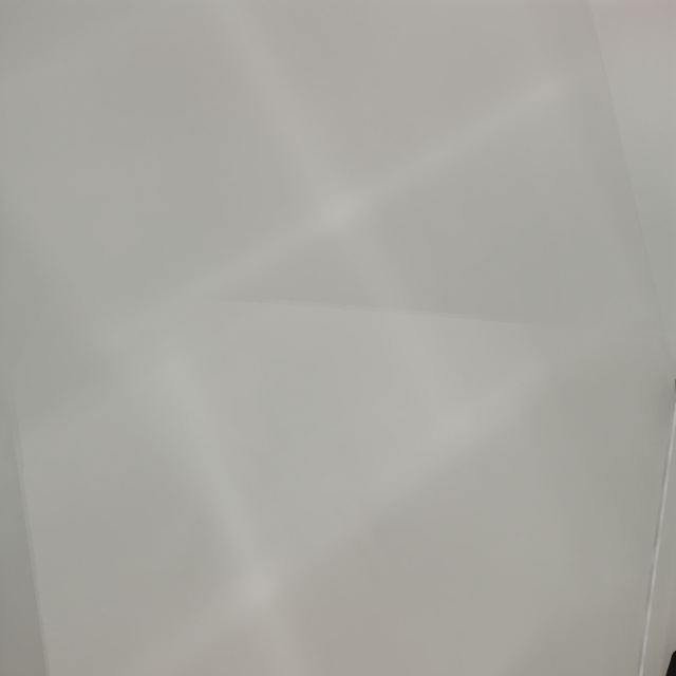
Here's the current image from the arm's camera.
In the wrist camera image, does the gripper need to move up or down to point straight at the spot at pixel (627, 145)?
up
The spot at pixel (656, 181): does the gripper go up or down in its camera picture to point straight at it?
up
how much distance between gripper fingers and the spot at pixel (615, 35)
9.1 centimetres
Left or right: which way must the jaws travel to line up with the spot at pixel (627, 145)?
right
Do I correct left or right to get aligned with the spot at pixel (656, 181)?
right
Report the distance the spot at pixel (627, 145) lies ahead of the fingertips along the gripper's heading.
2.3 centimetres
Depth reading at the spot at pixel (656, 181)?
10.1 centimetres
